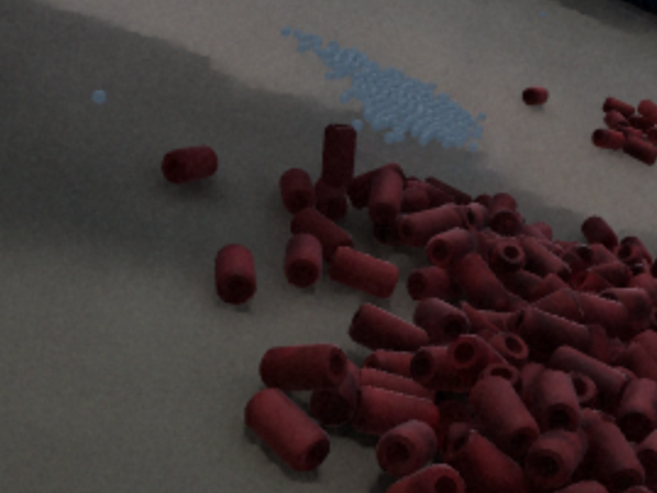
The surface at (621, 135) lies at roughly 39 cm from the camera.
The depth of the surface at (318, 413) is 17 cm.
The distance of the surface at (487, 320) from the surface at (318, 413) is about 4 cm.
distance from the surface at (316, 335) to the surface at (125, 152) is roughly 6 cm
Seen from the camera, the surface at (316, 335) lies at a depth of 19 cm.
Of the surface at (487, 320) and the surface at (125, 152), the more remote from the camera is the surface at (125, 152).
